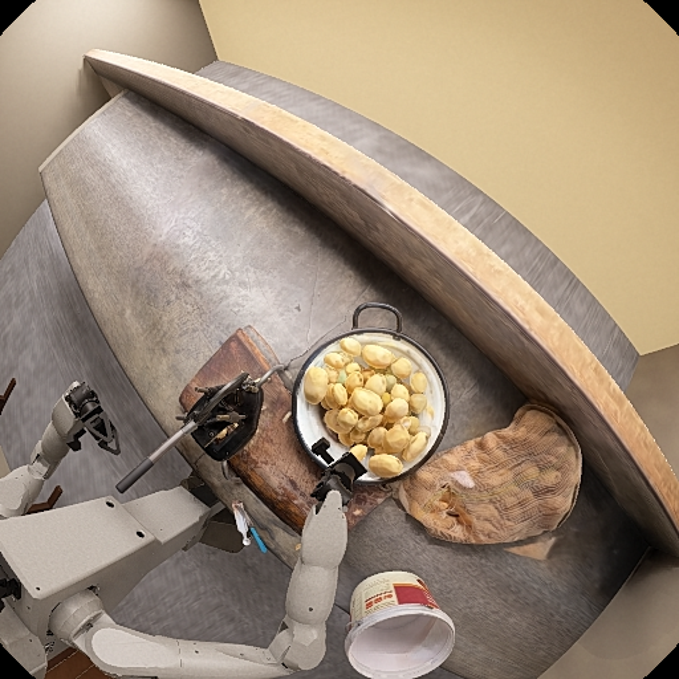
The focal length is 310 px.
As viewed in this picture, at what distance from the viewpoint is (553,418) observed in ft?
2.651

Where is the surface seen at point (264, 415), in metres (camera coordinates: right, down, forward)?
(-0.238, 0.242, 0.957)

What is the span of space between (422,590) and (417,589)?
0.021 m

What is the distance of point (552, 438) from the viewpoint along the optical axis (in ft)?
2.560

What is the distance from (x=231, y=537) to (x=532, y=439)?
147.4 centimetres

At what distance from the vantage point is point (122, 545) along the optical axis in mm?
497

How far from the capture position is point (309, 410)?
945 millimetres

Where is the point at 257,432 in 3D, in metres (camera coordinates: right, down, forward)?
(-0.258, 0.296, 0.942)

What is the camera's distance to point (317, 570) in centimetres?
52.0

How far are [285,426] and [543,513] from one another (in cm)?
89.1

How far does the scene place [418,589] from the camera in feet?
2.381

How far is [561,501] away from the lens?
721mm

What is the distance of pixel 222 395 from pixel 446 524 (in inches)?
30.61

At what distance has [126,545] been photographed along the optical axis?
1.664ft

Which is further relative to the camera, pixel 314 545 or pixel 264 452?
pixel 264 452

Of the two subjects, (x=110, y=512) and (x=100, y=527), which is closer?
(x=100, y=527)

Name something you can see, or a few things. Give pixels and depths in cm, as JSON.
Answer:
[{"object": "black fry cutter", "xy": [242, 411], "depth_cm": 84.0}, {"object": "peeled potato", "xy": [375, 464], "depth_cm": 83.9}]
